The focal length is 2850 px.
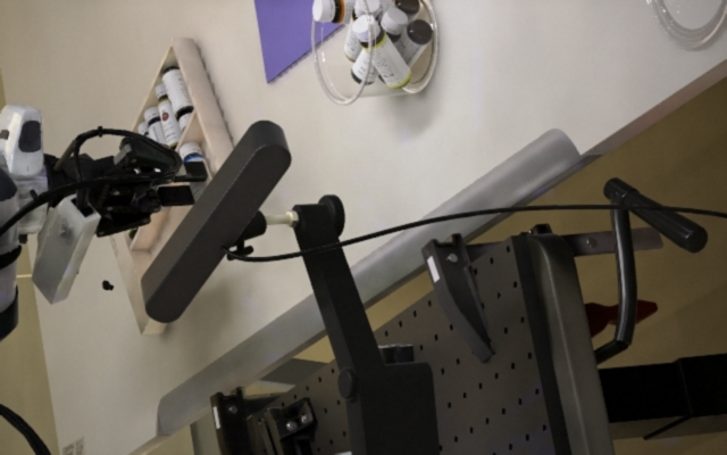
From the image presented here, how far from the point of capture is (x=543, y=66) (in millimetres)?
2358

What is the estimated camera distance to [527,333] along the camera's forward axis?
2.29 meters

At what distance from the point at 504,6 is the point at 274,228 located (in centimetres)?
51.1

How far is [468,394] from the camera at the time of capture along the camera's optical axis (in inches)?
93.72

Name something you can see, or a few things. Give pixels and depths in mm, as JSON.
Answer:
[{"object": "wooden box", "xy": [215, 152], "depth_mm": 2893}]

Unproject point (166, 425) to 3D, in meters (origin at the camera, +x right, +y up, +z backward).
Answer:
(-0.216, -0.217, -3.127)

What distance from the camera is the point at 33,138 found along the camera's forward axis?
2827mm

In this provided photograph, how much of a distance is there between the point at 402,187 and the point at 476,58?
0.598ft

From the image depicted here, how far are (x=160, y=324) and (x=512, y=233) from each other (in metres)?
0.89

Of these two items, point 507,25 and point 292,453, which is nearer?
point 507,25

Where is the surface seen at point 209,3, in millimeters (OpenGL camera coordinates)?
(-159, 231, -2953)

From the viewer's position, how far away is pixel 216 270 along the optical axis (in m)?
2.97

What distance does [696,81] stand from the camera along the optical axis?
2165 mm

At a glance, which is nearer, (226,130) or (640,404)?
(640,404)

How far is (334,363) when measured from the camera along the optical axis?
261.2 cm

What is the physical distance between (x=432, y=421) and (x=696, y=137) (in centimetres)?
137.7

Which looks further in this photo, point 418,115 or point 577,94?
point 418,115

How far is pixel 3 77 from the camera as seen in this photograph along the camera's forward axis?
11.530ft
